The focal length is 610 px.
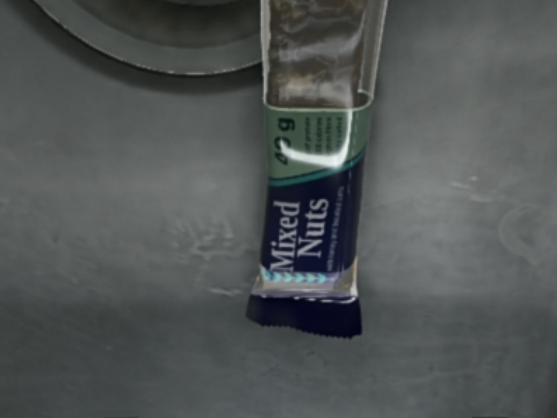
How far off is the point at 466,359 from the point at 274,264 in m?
0.109

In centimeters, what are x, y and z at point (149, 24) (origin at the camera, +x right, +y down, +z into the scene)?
(-4.1, -6.0, 20.2)

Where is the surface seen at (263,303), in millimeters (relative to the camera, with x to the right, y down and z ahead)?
(-6, 36, 238)

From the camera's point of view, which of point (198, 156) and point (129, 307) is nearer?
point (198, 156)

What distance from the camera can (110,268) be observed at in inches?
9.74

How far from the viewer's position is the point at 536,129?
8.06 inches

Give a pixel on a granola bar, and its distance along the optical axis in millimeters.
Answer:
[336,10], 173 millimeters

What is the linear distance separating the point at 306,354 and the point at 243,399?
4.0 cm

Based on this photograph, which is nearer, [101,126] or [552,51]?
[552,51]

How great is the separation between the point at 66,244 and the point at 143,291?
3.5 cm

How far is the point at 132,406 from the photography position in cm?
29.0

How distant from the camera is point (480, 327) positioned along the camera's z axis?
25.8 cm

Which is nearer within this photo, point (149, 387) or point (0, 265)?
point (0, 265)

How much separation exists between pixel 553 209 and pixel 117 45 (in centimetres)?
16.4

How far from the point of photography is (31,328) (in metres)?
0.265

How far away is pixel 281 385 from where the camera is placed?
0.921 feet

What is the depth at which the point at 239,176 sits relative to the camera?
0.223 m

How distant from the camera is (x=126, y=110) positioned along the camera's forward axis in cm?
21.1
